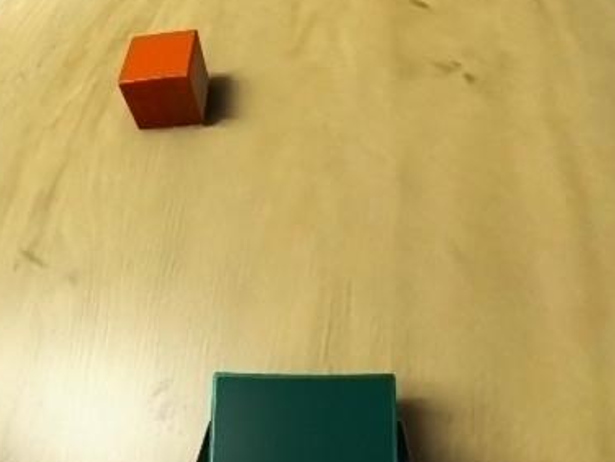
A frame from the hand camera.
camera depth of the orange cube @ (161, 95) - 219 mm.
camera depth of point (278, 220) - 216 mm.
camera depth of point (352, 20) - 287 mm.
